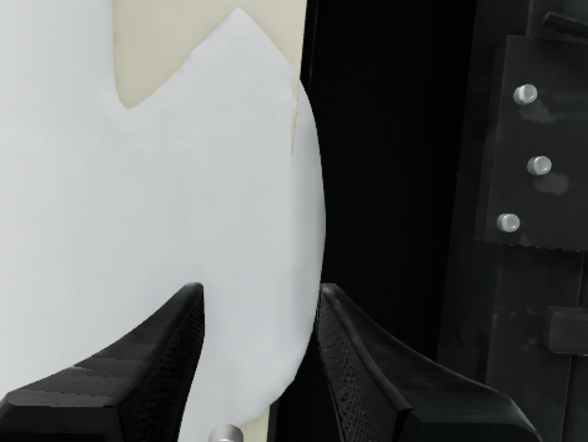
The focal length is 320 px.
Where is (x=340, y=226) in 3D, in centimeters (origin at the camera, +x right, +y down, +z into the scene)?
(3.6, 0.4, 27.7)

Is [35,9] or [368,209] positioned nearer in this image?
[35,9]

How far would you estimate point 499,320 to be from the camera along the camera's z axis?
17.1 cm

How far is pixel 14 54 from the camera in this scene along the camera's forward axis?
142 mm

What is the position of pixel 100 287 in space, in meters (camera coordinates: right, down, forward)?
(-0.097, 0.033, 0.151)

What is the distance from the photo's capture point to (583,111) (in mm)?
161

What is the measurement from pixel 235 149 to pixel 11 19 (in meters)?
0.12

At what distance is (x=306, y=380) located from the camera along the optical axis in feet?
0.92

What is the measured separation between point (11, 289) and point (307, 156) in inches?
6.41

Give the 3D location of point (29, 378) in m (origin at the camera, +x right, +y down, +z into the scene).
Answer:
(-0.133, 0.079, 0.150)

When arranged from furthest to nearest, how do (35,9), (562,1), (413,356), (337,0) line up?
(337,0) → (562,1) → (35,9) → (413,356)

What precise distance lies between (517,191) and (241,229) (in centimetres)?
12.9

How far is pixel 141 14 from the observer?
15.0 cm

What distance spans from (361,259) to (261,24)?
0.19 meters

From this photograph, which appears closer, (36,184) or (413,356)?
(413,356)

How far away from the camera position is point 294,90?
0.522ft

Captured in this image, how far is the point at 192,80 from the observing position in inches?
5.97

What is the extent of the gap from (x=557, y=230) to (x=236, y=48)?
0.565ft

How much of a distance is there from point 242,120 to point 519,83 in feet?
0.42

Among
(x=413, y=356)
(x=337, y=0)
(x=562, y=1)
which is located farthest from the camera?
(x=337, y=0)

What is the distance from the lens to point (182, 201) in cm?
15.4

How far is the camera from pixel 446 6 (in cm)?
27.7

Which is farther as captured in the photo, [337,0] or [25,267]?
[337,0]
